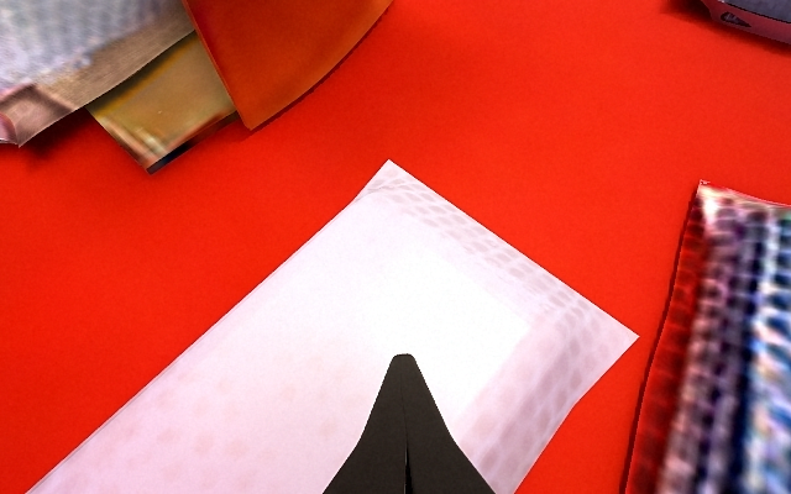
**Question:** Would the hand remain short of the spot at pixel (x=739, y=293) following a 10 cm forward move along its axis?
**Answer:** nope

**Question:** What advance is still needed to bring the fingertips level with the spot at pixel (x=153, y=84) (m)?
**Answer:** ~0.191 m

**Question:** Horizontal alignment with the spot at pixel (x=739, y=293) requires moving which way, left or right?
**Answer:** right

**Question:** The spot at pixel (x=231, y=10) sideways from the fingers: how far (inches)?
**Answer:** left 2.9 in

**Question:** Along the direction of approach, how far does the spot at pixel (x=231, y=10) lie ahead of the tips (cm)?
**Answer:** ~15.1 cm

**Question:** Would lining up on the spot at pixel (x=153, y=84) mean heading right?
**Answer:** nope

